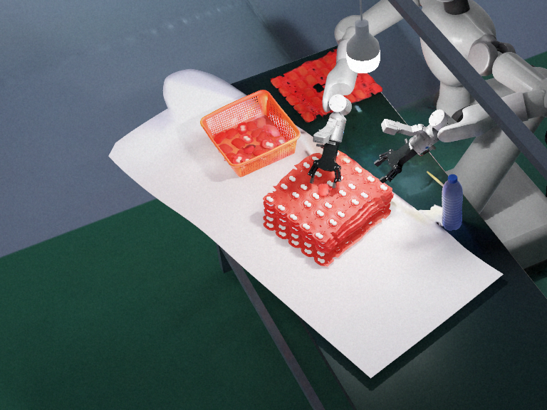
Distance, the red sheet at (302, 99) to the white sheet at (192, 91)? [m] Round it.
~0.4 m
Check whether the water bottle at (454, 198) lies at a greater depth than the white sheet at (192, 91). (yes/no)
No
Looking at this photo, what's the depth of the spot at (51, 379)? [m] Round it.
~4.8 m
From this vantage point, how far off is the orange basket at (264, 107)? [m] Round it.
~4.5 m
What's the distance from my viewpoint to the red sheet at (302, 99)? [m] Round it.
~4.6 m
